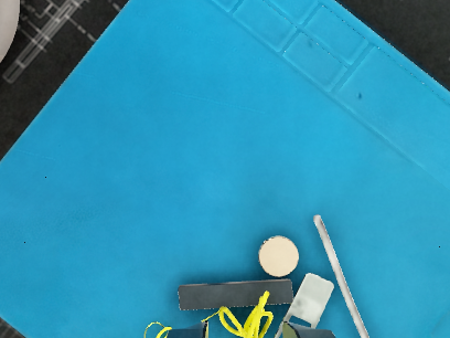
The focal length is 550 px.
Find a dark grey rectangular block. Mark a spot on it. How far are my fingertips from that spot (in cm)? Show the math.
Where the fingertips would meet: pixel (245, 329), depth ≈ 22.5 cm
Dark grey rectangular block: pixel (205, 300), depth ≈ 23.7 cm
Ahead = object depth - fingertip depth = 23.7 - 22.5 = 1.2 cm
Right of the fingertips ≈ -1.7 cm
Down from the fingertips ≈ -0.9 cm
Straight-line distance = sqrt(ahead^2 + right^2 + down^2) = sqrt(1.2^2 + (-1.7)^2 + (-0.9)^2) = 2.3 cm
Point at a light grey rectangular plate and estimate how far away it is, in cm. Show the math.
Position in the image: (315, 299)
Edges: (288, 307), (318, 322)
Span in the image = sqrt((318 - 288)^2 + (322 - 307)^2) = 34 px
Actual span ≈ 1.4 cm
Distance = focal length * actual span / span in the image = 550 * 1.4 / 34 = 22.6 cm
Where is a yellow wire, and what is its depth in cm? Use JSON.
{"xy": [259, 308], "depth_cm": 23.2}
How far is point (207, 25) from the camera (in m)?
0.24
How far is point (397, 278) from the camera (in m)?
0.24
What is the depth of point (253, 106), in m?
0.24
